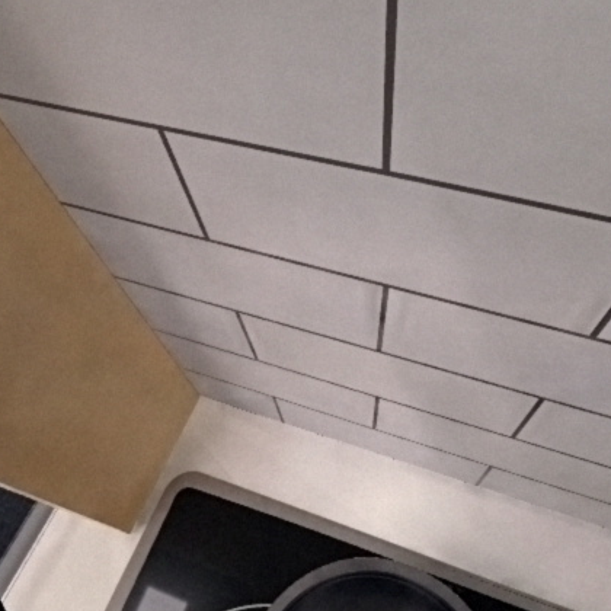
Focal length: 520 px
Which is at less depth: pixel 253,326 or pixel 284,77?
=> pixel 284,77
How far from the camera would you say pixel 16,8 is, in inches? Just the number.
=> 3.9
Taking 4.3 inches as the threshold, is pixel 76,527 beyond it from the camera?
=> yes
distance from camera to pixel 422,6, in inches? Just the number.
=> 2.8
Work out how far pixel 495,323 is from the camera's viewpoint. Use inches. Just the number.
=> 5.0
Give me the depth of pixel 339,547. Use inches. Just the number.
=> 9.1
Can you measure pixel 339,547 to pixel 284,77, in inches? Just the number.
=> 8.0
